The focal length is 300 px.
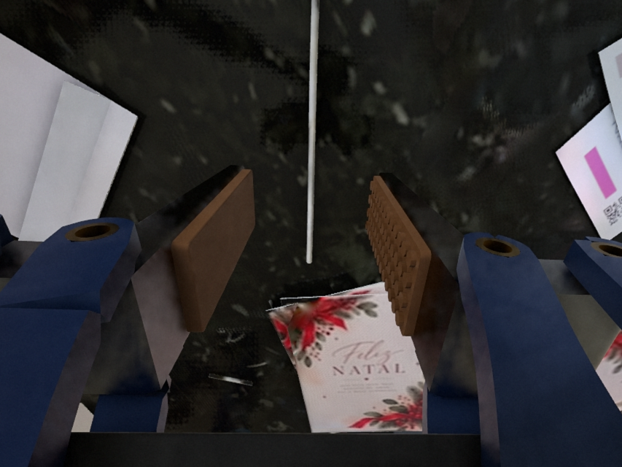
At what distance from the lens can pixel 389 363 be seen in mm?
214

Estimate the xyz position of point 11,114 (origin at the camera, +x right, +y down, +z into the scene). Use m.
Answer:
(-0.144, -0.058, 0.158)

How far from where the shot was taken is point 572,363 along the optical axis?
24 millimetres

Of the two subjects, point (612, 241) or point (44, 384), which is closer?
point (44, 384)

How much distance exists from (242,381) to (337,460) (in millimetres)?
245

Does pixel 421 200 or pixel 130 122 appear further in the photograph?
pixel 130 122

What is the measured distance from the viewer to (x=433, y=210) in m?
0.07

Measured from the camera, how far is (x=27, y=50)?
145 millimetres

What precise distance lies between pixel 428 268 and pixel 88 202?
0.19 meters

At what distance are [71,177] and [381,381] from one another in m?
0.23

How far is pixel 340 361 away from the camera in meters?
0.22

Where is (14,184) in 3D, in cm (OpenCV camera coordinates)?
(-15.7, -2.6, 17.3)

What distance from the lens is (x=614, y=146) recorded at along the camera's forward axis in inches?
6.05

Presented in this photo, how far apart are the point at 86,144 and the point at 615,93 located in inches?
10.53

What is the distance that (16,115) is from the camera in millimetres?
158

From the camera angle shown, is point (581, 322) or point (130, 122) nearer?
point (581, 322)

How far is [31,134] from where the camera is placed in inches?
6.35

